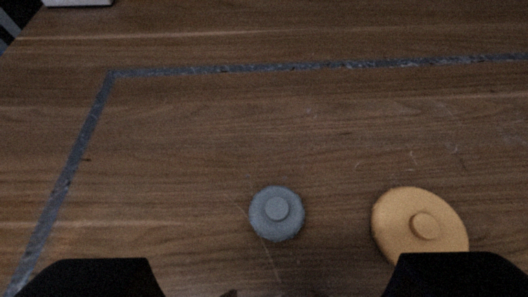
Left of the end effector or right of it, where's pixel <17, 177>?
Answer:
left
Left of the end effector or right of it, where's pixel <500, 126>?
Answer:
right
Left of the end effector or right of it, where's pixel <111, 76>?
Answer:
left
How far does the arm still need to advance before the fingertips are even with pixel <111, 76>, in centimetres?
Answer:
approx. 30.1cm
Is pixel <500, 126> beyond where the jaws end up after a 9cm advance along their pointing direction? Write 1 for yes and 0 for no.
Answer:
1
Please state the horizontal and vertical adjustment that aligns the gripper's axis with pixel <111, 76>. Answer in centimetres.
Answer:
25.7cm left, 11.2cm up
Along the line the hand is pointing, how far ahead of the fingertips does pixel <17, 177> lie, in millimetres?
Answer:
approx. 167mm
